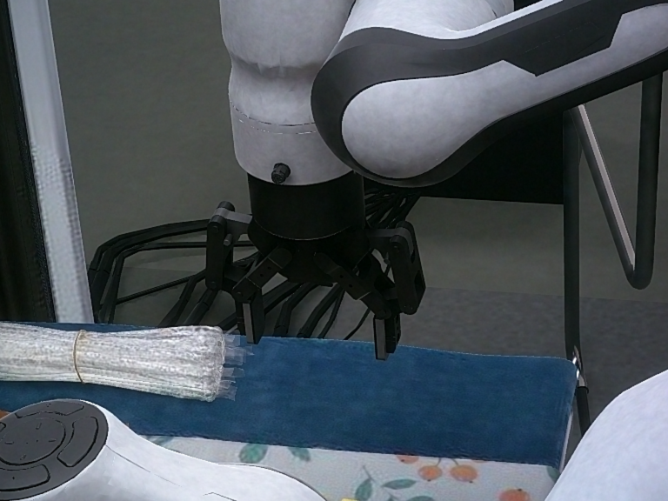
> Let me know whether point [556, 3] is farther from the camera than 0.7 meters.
Yes.
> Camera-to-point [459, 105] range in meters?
1.35 meters.
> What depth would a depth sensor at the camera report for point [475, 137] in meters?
1.36 meters.
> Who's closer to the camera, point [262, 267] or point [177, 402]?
Point [262, 267].
